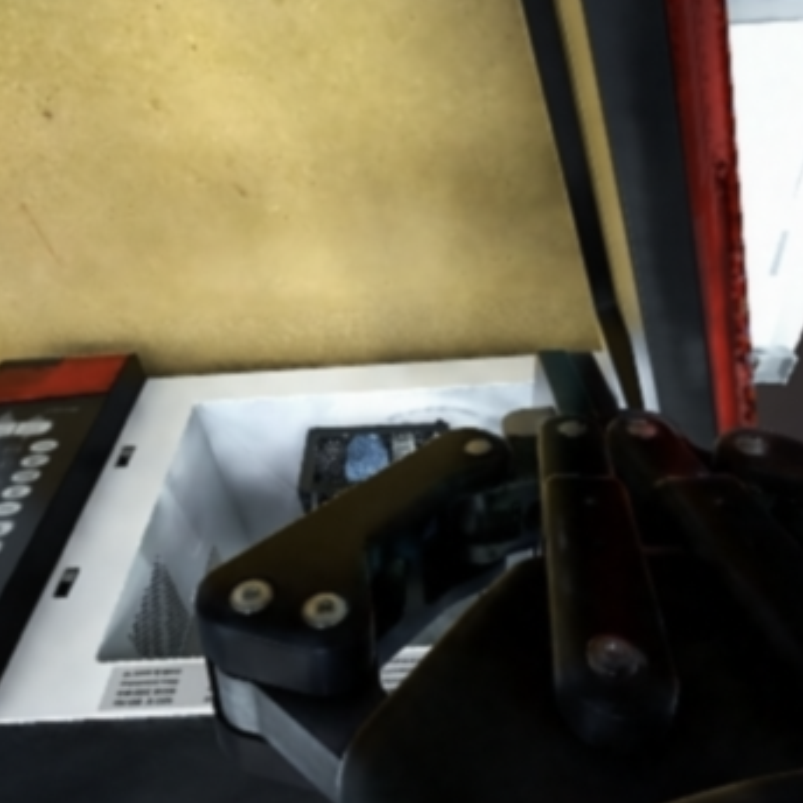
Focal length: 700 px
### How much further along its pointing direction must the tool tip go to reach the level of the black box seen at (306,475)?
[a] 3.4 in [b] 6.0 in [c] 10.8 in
c

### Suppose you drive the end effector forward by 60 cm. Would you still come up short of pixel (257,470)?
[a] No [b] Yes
a

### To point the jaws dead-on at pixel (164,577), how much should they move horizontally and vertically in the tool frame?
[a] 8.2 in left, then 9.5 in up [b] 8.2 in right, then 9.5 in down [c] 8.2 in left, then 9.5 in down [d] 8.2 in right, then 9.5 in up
c

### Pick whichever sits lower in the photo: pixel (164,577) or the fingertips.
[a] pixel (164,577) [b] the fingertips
a

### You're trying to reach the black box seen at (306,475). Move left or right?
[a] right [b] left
b

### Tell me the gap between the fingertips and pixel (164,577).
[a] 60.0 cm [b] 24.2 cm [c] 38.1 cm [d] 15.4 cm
c

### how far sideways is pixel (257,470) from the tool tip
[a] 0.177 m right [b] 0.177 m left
b

